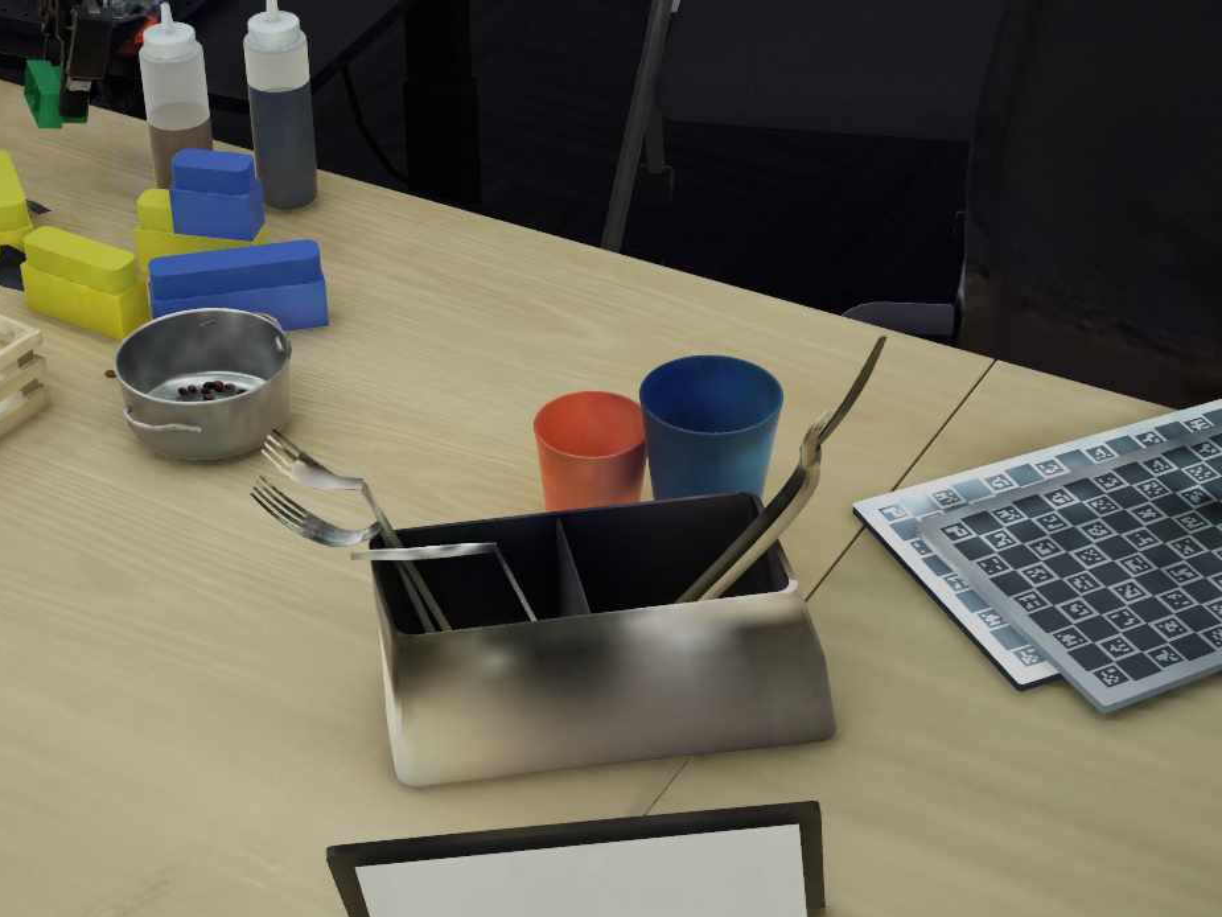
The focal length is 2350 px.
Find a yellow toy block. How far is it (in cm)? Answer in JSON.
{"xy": [62, 278], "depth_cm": 172.1}
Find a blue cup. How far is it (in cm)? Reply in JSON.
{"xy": [715, 436], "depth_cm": 139.7}
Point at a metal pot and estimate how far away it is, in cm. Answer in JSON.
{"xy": [238, 358], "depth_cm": 166.8}
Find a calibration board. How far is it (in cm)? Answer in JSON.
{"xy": [1081, 537], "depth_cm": 149.4}
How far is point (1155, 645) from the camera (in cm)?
140.7
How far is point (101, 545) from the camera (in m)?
1.522
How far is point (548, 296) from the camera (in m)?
1.764
